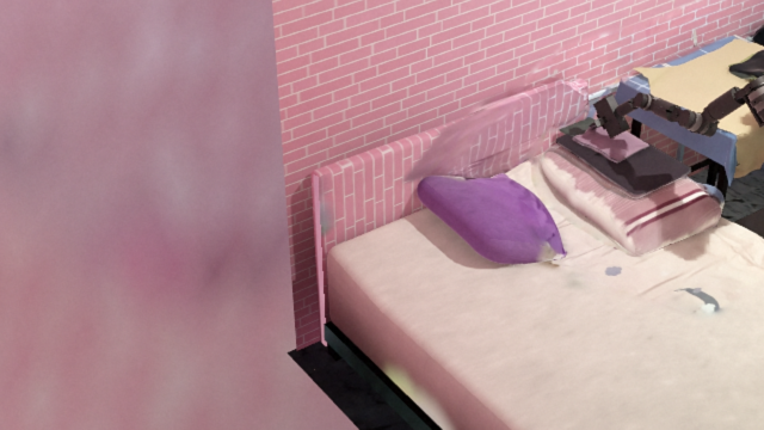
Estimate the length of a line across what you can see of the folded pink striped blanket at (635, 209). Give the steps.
Physical span: about 62.1 cm
Opposite edges: (555, 189), (711, 228)
Span in the image = sqrt((711 - 555)^2 + (228 - 189)^2) = 161 px
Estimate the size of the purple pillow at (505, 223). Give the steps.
Physical span: about 49.3 cm
Opposite edges: (454, 176), (547, 261)
Span in the image = sqrt((547 - 454)^2 + (261 - 176)^2) = 126 px
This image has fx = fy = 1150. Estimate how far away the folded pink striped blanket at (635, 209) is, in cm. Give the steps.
Depth = focal length * physical span / span in the image = 1150 * 62.1 / 161 = 443.6 cm
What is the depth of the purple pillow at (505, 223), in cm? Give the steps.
Depth = focal length * physical span / span in the image = 1150 * 49.3 / 126 = 450.0 cm
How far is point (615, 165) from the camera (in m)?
4.546
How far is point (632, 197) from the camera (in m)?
4.398
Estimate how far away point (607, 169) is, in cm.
452.5
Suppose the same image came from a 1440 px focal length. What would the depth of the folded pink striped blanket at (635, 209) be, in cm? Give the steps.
Depth = focal length * physical span / span in the image = 1440 * 62.1 / 161 = 555.4 cm
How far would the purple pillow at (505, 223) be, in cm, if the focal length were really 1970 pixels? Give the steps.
Depth = focal length * physical span / span in the image = 1970 * 49.3 / 126 = 770.8 cm
